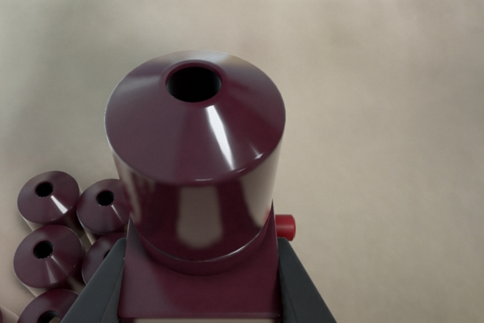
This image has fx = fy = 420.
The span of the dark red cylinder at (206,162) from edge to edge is 27 millimeters.
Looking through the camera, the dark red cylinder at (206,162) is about 60 millimeters away.
